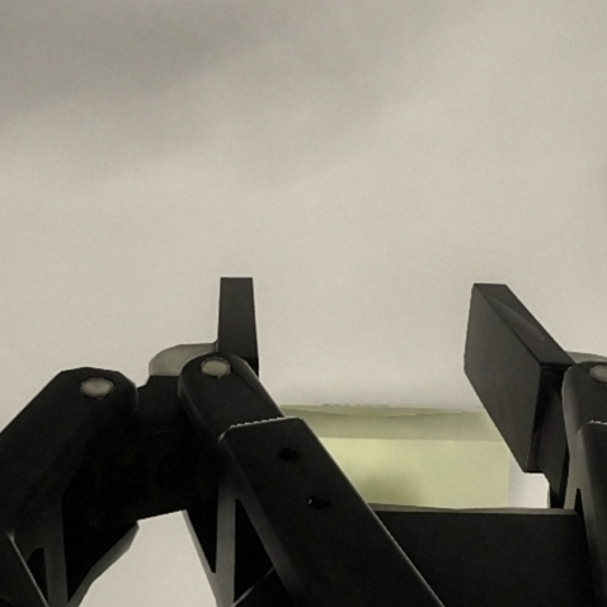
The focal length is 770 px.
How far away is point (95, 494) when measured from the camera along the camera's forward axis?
4.63 inches

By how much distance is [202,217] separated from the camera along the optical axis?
0.782ft

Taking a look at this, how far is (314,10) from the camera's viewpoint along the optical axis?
22.7 centimetres

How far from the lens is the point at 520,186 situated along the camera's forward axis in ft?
0.805

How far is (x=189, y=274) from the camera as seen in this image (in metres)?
0.242

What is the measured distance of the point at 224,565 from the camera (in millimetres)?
111

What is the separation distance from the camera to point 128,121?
0.229 metres

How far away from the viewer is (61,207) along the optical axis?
0.233 m

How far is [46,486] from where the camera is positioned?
0.098 meters
